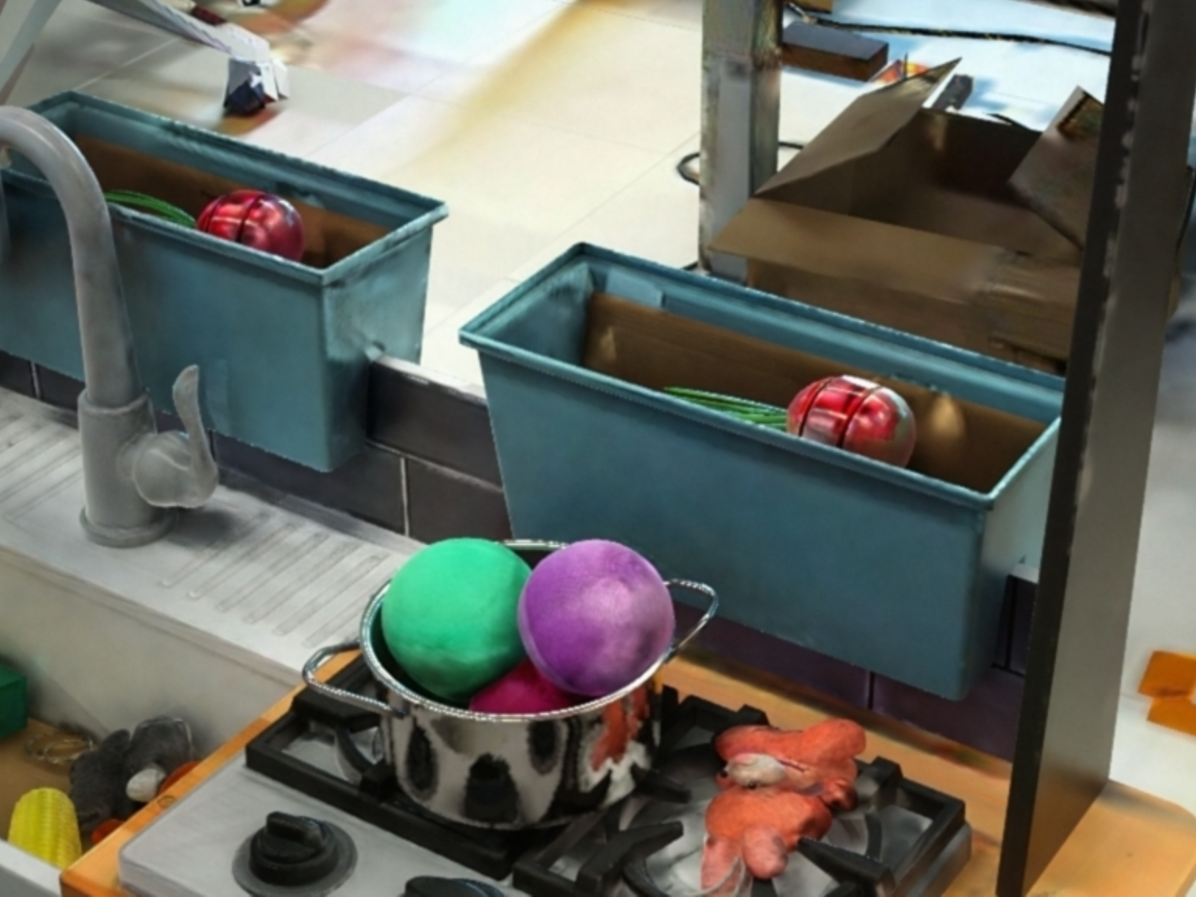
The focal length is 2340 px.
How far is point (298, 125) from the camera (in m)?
3.081
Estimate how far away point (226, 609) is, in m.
1.141
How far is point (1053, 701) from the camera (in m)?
0.920
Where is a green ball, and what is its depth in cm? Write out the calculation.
Position in the image: (452, 633)
Edges: (450, 699), (459, 538)
Apparent size = sqrt((459 - 450)**2 + (699 - 538)**2) = 161 px
Actual size ~ 6.6 cm
Distance = focal length * actual size / apparent size = 2340 * 6.6 / 161 = 95.9 cm
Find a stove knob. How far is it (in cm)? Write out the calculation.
Position in the image: (288, 841)
Edges: (250, 843), (339, 860)
Apparent size = sqrt((339 - 250)**2 + (860 - 843)**2) = 91 px
Actual size ~ 3.7 cm
Distance = focal length * actual size / apparent size = 2340 * 3.7 / 91 = 95.1 cm
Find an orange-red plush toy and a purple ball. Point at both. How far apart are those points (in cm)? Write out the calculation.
Orange-red plush toy: pixel (780, 765), depth ~ 96.1 cm
Purple ball: pixel (589, 586), depth ~ 92.7 cm
Difference across the image ~ 10.9 cm
Depth difference = 96.1 - 92.7 = 3.4 cm
Straight-line distance = sqrt(difference across the image**2 + depth difference**2) = sqrt(10.9**2 + 3.4**2) = 11.4 cm
